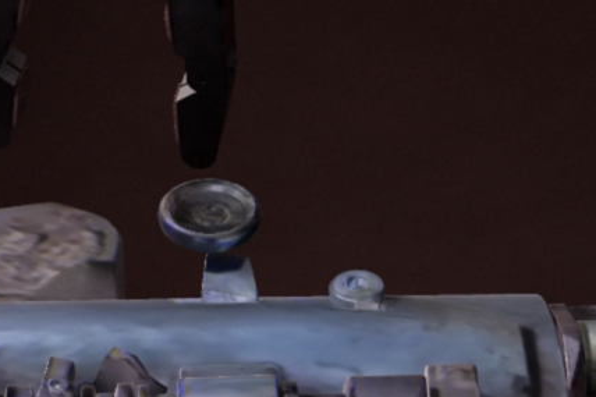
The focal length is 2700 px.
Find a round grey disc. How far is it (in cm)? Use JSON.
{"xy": [194, 209], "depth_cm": 131.7}
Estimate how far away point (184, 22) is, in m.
1.481
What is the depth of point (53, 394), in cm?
116.7
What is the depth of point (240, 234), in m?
1.295
